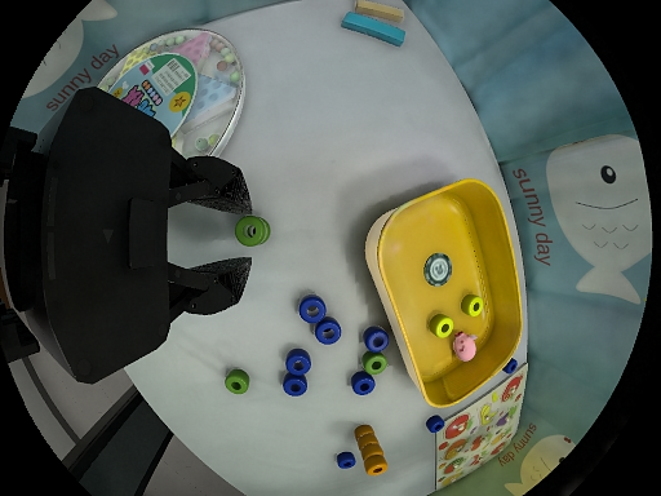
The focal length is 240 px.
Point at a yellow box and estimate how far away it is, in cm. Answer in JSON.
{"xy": [478, 269], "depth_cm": 27.6}
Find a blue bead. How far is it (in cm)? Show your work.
Pixel: (304, 305)
Endpoints: (298, 308), (326, 308)
Size in the image = 326 - 298 = 28 px
Physical size ≈ 2.8 cm
Depth = focal length * physical size / size in the image = 240 * 2.8 / 28 = 24.0 cm
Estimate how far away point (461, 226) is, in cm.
26.8
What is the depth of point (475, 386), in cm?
22.4
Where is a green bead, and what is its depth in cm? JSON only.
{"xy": [243, 381], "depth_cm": 22.1}
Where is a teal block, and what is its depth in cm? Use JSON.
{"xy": [391, 32], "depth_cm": 23.3}
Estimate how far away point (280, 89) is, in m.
0.23
